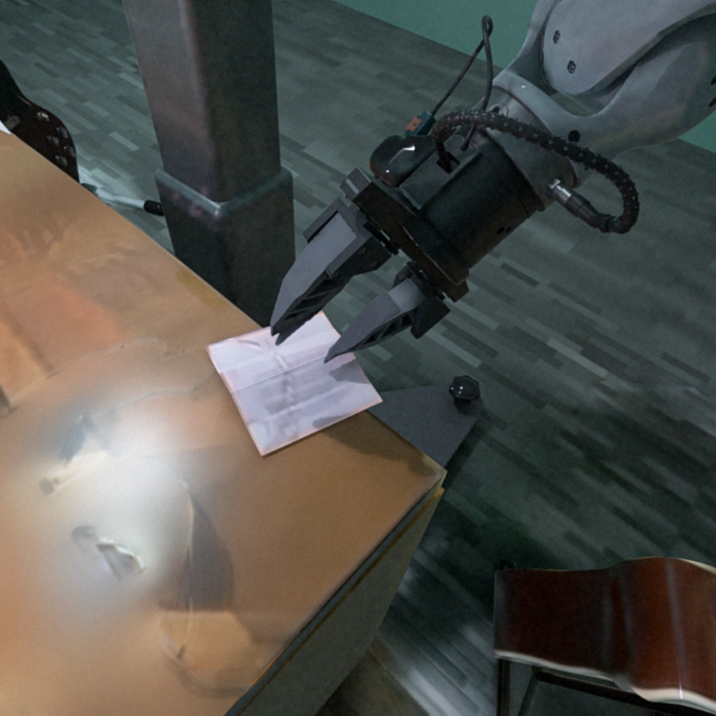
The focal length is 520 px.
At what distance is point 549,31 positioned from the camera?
0.282m

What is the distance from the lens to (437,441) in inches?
41.58

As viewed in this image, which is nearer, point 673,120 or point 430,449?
point 673,120

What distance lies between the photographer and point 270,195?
0.595m

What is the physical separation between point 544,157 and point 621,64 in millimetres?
52

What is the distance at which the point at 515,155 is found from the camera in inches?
11.07

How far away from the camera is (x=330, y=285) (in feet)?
1.026

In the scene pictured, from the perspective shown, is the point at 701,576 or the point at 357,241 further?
the point at 701,576

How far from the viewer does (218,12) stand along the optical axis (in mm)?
435

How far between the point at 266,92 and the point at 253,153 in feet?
0.200

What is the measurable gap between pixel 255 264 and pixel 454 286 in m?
0.342

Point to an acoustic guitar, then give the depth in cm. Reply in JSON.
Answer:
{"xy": [650, 639], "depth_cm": 39.6}

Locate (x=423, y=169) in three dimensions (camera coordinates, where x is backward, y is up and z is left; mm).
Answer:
(-302, 109, -38)

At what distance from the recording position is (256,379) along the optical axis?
380 millimetres

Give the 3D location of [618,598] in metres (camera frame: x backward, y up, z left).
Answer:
(-0.457, -0.211, -0.229)

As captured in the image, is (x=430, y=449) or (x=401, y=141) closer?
(x=401, y=141)

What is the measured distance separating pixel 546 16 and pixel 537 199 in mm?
101

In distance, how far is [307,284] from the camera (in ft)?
0.991
